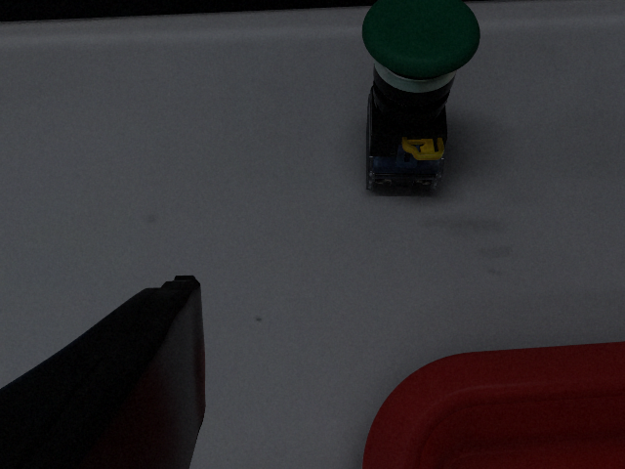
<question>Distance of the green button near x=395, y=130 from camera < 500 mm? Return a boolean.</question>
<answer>true</answer>
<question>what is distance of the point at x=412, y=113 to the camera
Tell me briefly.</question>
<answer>Around 231 mm.</answer>
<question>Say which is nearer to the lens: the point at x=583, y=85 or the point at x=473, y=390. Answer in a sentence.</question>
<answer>The point at x=473, y=390 is closer.</answer>
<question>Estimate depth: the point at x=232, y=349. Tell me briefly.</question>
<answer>Depth: 239 mm.</answer>
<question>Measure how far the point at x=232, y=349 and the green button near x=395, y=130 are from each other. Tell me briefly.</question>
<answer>approx 97 mm</answer>
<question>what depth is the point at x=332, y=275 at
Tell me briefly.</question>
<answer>Roughly 253 mm.</answer>
